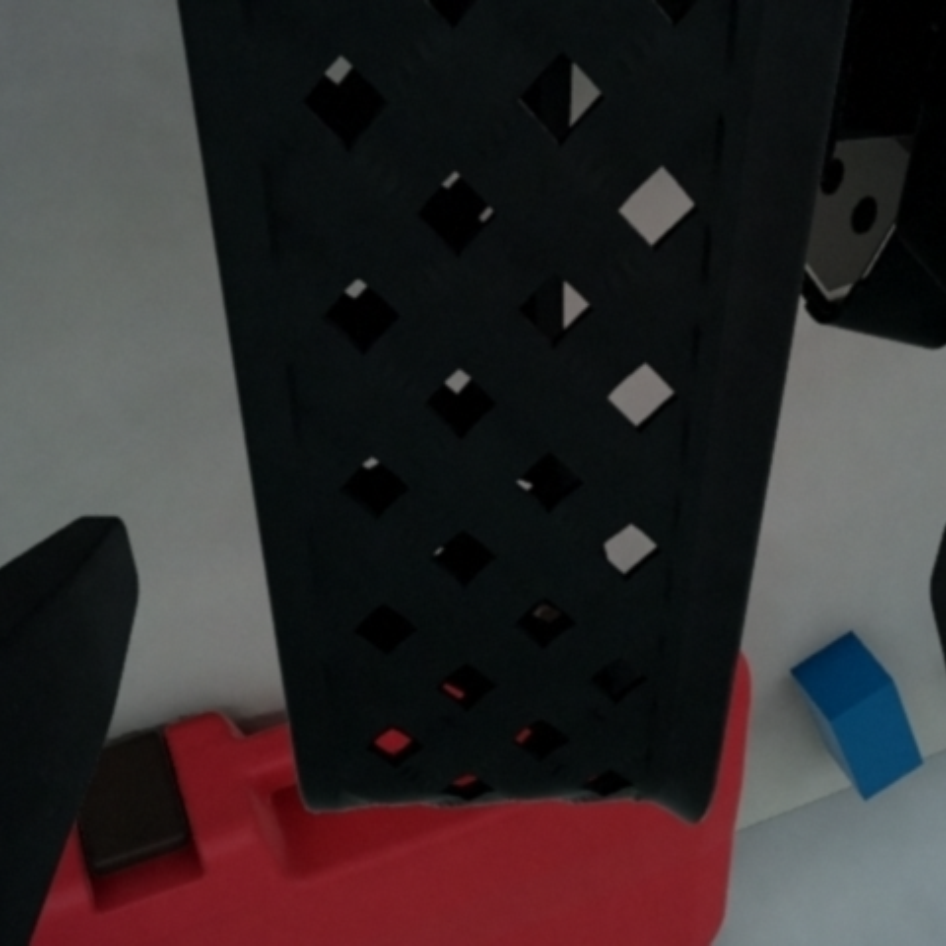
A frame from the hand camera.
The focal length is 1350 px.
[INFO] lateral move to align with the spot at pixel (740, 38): 2 cm to the right
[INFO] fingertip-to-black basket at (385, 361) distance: 3 cm
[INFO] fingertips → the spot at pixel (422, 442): 3 cm
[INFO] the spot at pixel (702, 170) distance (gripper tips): 4 cm
